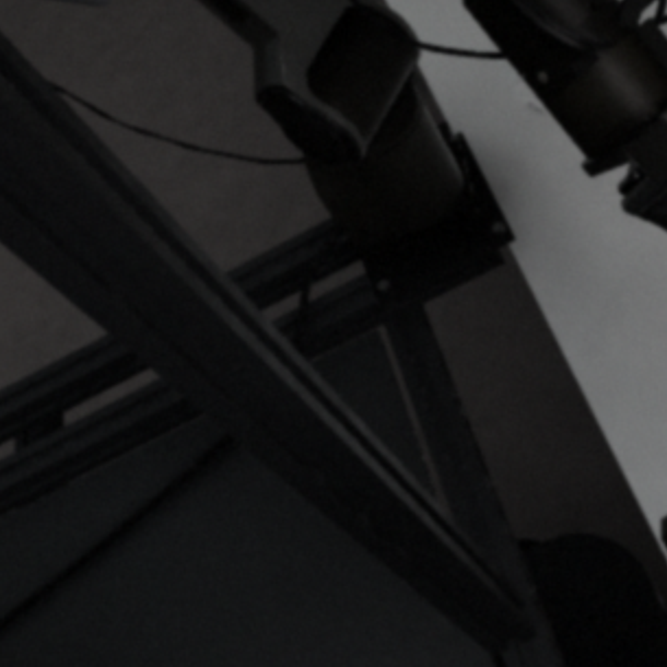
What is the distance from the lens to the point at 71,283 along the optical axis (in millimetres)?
288

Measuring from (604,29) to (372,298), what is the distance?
34.0 centimetres

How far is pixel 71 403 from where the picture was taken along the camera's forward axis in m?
0.861

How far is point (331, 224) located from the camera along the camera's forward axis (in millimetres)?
803

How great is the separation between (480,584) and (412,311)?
28.9 centimetres

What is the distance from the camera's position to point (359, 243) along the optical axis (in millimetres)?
732

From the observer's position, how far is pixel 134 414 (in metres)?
0.788

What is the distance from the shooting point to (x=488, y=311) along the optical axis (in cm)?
163.6

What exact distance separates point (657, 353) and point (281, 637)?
0.309 metres

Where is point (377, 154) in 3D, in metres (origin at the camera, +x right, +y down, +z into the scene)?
(0.030, -0.118, 0.651)

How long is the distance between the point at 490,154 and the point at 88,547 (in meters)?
0.436

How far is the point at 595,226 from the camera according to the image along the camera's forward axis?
2.289ft

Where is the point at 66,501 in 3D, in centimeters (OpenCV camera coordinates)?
(-20.9, 13.3, 80.4)

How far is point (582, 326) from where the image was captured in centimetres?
65.9

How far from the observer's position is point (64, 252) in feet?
0.919

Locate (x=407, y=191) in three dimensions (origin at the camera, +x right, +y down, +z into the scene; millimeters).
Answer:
(52, -99, 684)
